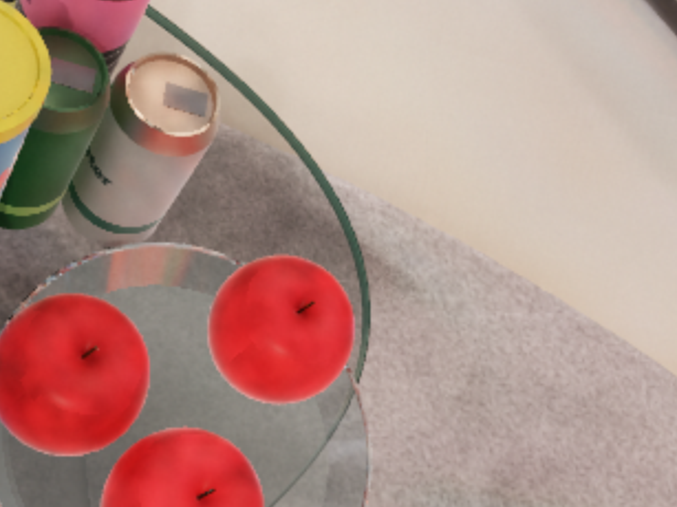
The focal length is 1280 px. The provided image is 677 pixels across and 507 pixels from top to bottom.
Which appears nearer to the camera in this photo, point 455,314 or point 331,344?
point 331,344

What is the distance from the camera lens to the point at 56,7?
0.601 m

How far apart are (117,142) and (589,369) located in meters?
0.797

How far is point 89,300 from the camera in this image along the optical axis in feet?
1.967

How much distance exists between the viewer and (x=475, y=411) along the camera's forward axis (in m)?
1.226

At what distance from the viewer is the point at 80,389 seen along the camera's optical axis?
576 mm

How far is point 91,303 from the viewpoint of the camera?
23.56 inches

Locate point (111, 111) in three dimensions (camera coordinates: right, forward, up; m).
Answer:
(-0.110, 0.609, 0.069)

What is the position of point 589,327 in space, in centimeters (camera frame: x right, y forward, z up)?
(25.5, 133.1, -7.4)

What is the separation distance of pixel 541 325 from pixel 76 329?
0.788 m

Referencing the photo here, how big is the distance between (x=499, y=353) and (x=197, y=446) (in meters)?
0.715

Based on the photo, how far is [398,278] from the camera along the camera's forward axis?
125.7 centimetres

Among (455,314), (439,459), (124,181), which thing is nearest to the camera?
(124,181)

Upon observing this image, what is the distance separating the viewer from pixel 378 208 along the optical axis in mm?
1285

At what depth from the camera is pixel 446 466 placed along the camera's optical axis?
3.892 feet

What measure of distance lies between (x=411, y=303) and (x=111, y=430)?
26.89 inches
